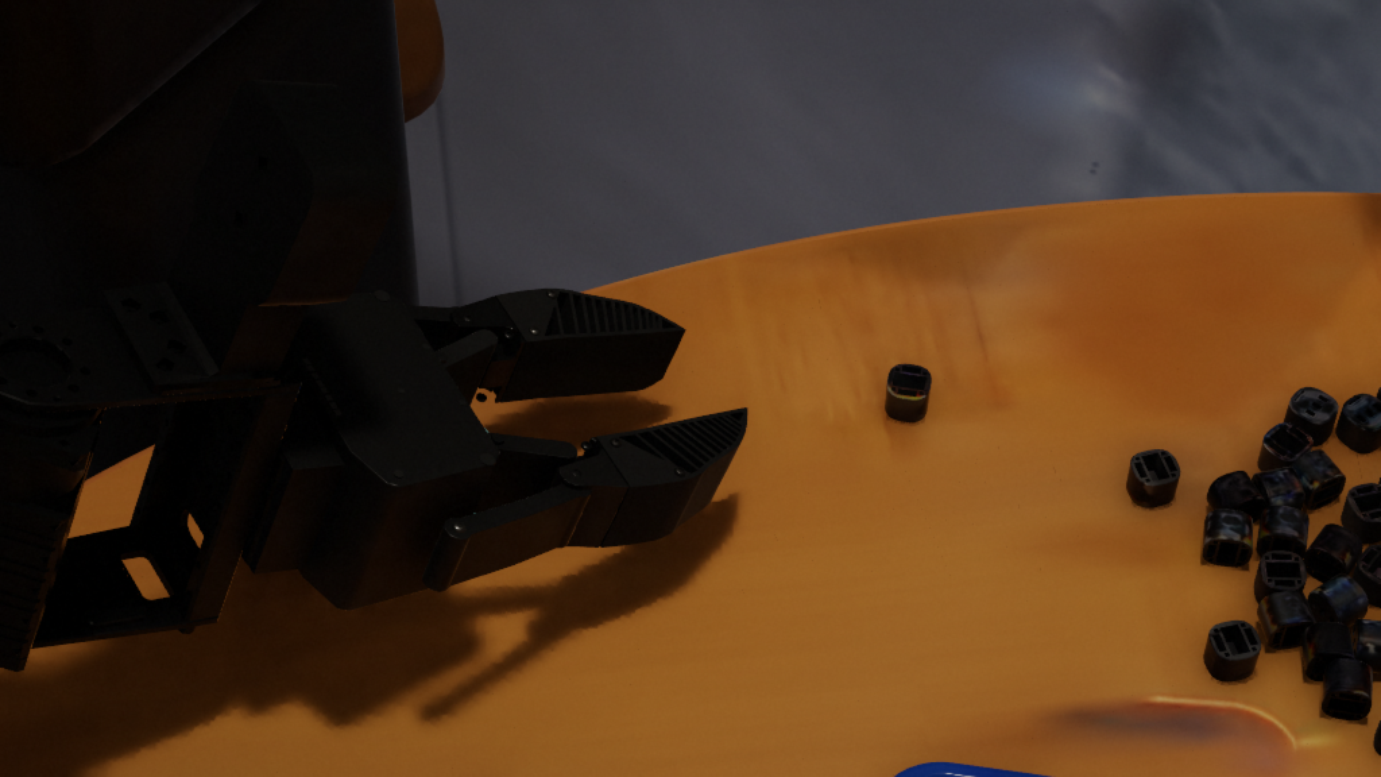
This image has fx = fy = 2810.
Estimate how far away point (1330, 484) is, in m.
0.923
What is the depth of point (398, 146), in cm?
109.3
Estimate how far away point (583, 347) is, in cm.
90.2
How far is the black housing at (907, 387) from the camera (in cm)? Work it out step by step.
True size: about 2.0 cm
Edge pixels: (903, 422), (911, 364)
Apparent size = sqrt((911 - 903)^2 + (422 - 364)^2) = 59 px
Distance from the camera = focal length * true size / apparent size = 2810 * 2.0 / 59 = 95.3 cm
